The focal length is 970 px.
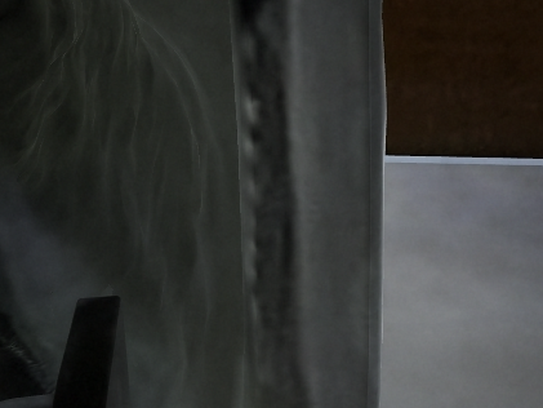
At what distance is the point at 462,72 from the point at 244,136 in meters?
0.759

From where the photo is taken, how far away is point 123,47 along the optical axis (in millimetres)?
456

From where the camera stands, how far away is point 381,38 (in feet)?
0.703

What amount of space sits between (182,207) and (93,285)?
4.12 inches

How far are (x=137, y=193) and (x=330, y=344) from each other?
0.619 feet

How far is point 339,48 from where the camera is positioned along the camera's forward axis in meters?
0.213

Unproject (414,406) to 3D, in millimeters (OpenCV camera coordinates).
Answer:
(77, 108, 523)

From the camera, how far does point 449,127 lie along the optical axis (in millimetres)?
967

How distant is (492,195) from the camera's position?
878 millimetres

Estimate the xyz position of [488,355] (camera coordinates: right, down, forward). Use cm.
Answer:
(12.9, 9.1, 58.4)

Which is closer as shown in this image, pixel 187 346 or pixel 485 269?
pixel 187 346

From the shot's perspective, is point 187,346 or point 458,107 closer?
point 187,346

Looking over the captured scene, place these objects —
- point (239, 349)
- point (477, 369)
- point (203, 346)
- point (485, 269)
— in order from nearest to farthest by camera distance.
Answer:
point (239, 349) < point (203, 346) < point (477, 369) < point (485, 269)

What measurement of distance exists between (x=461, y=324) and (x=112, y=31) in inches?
11.52

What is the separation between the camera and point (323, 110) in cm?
21.7

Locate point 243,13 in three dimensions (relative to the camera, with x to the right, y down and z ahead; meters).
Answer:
(-0.006, -0.041, 0.210)

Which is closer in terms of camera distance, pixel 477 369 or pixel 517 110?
pixel 477 369

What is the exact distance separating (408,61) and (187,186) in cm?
62.5

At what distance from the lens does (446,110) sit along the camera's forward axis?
96.1 centimetres

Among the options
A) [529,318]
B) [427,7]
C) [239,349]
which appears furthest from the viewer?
[427,7]

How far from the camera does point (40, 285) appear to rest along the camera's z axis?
464 mm

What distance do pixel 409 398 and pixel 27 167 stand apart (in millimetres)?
252

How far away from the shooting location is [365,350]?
0.238m
